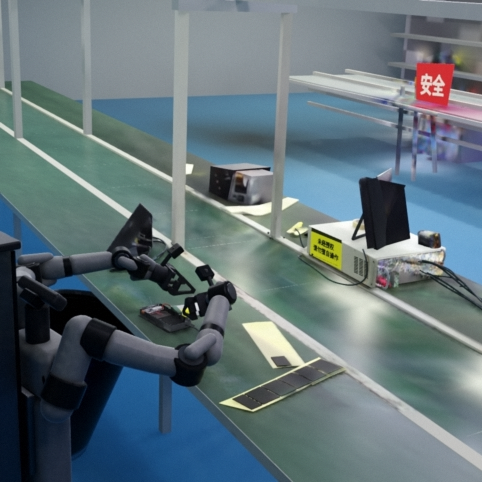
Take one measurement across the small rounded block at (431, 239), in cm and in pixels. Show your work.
Physical span ≈ 7.9 cm
Endpoints: (417, 239), (440, 239)
Span in pixels = 440 − 417 = 23 px
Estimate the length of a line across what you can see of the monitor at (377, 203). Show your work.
Physical span ≈ 25.2 cm
Endpoints: (375, 177), (381, 247)
Span in pixels = √((381 − 375)² + (247 − 177)²) = 70 px
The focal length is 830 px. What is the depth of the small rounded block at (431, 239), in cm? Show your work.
Depth = focal length × physical span ÷ span in pixels = 830 × 7.9 ÷ 23 = 285.1 cm
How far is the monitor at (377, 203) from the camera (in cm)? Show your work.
Depth = focal length × physical span ÷ span in pixels = 830 × 25.2 ÷ 70 = 298.8 cm
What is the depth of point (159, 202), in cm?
395.1
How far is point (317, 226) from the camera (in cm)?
319.8
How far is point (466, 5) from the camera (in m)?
2.034
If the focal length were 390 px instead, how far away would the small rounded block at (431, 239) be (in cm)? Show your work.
Depth = focal length × physical span ÷ span in pixels = 390 × 7.9 ÷ 23 = 134.0 cm
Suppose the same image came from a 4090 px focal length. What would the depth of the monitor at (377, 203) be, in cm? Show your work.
Depth = focal length × physical span ÷ span in pixels = 4090 × 25.2 ÷ 70 = 1472.4 cm
